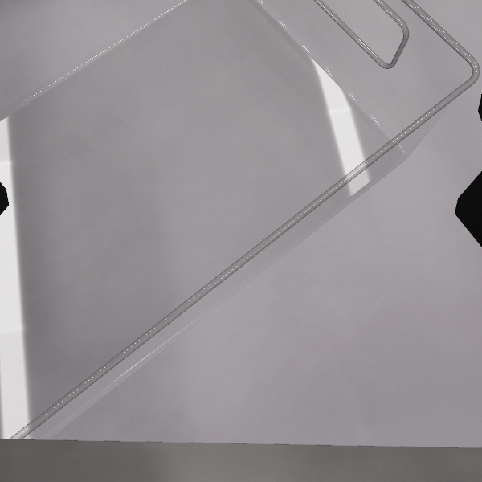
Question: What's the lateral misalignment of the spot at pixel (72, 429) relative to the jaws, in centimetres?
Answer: Left by 7.1 centimetres.

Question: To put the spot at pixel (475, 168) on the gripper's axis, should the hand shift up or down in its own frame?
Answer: Down.

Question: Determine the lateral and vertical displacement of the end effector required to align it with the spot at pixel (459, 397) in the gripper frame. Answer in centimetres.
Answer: Right by 10.6 centimetres, down by 15.6 centimetres.

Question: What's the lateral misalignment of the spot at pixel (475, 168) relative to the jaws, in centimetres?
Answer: Right by 12.8 centimetres.

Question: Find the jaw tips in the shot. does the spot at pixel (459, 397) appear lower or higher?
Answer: Lower.

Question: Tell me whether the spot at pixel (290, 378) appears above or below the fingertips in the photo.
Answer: Below.

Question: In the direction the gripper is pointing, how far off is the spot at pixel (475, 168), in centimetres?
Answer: 17.0 centimetres.

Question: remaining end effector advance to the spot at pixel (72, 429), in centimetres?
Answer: 7.5 centimetres.

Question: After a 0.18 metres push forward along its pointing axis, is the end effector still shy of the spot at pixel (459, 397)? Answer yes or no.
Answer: No.

